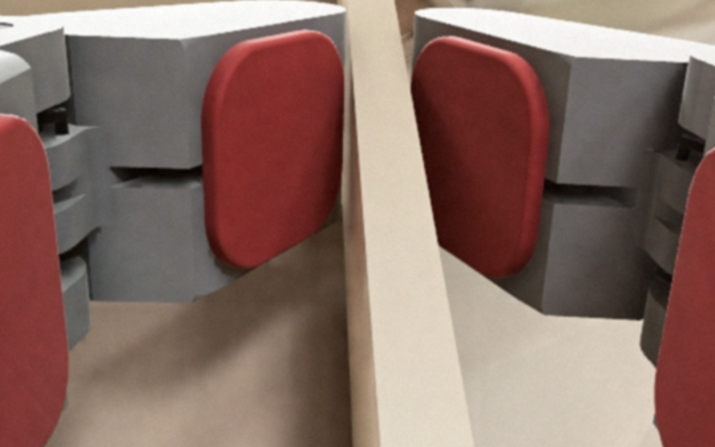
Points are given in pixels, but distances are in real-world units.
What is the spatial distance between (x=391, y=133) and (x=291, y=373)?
0.145 ft

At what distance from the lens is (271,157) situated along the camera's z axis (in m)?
0.112

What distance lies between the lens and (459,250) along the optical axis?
0.119 meters

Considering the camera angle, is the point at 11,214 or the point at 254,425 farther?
the point at 254,425

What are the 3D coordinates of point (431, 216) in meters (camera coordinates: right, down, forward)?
(0.009, -0.001, 0.095)

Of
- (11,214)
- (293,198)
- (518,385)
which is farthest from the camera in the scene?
(518,385)

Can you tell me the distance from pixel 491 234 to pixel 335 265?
4.6 cm

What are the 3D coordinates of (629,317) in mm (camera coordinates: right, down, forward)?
(36, 12, 107)

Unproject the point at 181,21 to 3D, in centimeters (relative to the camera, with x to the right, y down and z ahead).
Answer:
(-2.3, -2.6, 10.8)

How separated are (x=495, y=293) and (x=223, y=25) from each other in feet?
0.599

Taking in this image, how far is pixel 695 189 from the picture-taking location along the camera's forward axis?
0.072 metres

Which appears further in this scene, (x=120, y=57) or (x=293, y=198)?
(x=293, y=198)

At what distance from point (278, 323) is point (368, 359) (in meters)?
0.055

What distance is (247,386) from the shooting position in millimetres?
128

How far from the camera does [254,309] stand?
0.463ft

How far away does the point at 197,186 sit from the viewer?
103 millimetres

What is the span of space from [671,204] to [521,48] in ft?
0.089

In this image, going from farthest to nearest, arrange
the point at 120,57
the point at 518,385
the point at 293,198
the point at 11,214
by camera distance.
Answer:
the point at 518,385 → the point at 293,198 → the point at 120,57 → the point at 11,214

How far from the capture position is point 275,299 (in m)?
0.143

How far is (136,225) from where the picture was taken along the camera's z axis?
4.09 inches

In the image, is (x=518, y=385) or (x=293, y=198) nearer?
(x=293, y=198)

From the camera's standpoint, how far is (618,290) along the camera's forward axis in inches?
4.15
